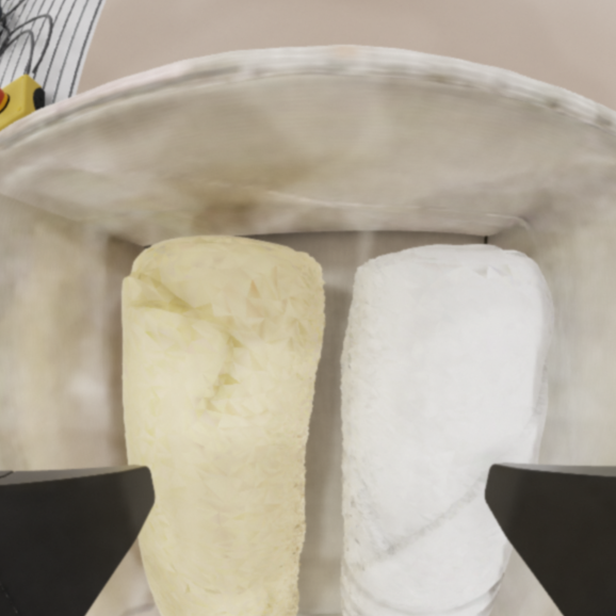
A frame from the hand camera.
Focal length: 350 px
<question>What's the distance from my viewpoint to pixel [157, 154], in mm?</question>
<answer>88</answer>
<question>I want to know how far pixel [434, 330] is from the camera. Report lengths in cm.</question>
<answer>10.2</answer>
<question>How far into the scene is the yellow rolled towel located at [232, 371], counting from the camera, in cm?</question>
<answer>10.1</answer>
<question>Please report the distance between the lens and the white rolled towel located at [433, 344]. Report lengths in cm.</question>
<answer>10.2</answer>
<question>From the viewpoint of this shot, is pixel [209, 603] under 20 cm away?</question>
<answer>Yes.</answer>
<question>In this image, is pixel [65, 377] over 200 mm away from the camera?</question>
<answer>No.</answer>
